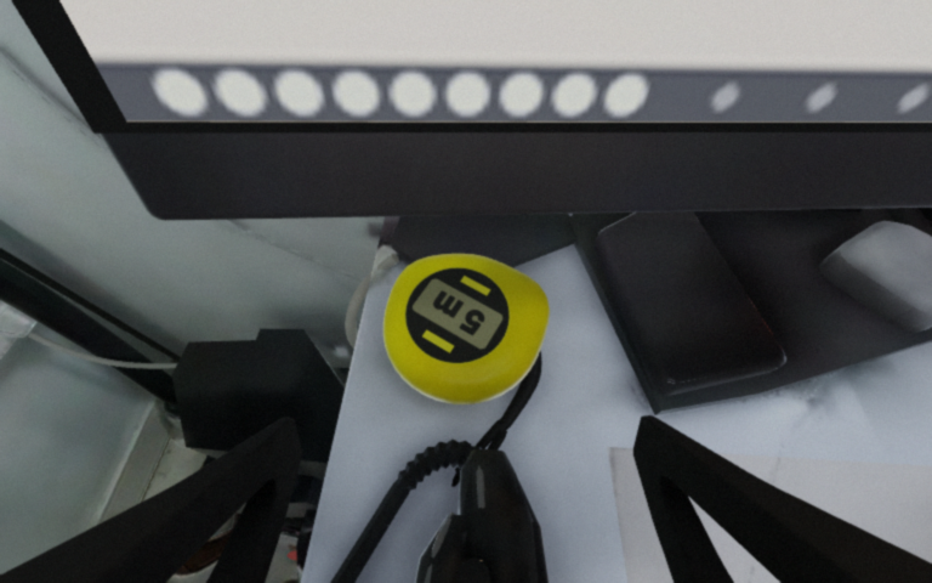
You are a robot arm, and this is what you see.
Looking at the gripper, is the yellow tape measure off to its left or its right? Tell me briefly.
The yellow tape measure? left.
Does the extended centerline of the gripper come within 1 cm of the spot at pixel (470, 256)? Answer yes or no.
No
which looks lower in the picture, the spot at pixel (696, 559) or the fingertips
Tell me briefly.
The spot at pixel (696, 559) is lower in the picture.
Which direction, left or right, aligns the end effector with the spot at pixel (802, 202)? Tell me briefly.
Looks like right.
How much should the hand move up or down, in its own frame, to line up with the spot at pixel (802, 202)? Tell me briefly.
Target offset 6.1 cm up.
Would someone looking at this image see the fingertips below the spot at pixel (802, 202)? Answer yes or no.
Yes.
